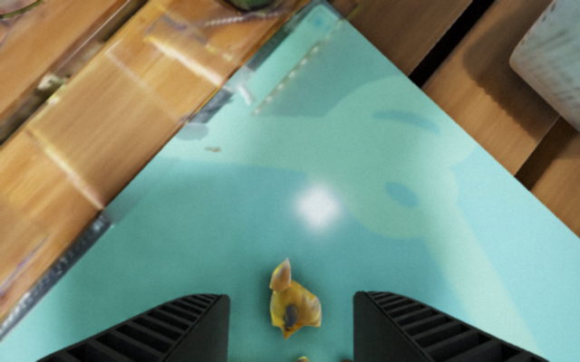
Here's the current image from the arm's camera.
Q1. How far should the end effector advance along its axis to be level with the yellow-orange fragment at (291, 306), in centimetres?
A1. 1.5 cm

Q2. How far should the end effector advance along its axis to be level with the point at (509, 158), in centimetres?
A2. 2.8 cm

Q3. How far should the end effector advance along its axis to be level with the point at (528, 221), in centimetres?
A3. 2.4 cm

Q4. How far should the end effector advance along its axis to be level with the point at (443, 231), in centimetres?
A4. 2.4 cm

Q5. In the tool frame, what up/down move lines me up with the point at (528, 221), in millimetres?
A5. Up by 33 mm

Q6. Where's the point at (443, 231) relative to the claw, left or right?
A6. Right

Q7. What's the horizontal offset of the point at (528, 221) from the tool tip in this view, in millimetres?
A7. Right by 115 mm

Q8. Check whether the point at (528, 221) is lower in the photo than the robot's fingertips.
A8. No

